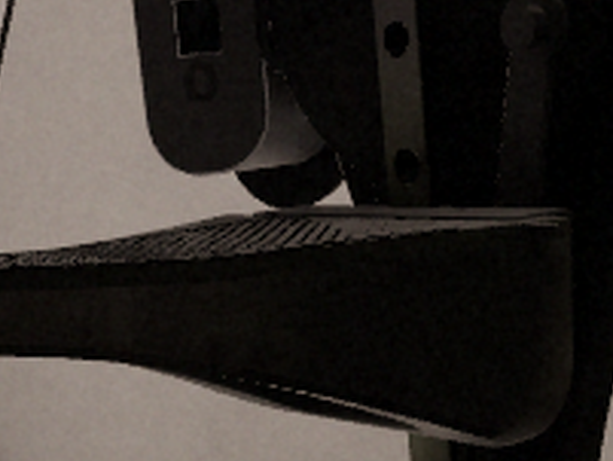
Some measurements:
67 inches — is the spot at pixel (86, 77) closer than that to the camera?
Yes.
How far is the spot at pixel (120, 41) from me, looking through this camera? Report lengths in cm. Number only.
76.5
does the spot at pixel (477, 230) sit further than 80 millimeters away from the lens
Yes.
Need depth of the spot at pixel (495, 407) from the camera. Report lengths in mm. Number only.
179
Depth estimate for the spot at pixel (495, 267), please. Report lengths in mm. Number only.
178
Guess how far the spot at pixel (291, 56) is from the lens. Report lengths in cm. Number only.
21.9
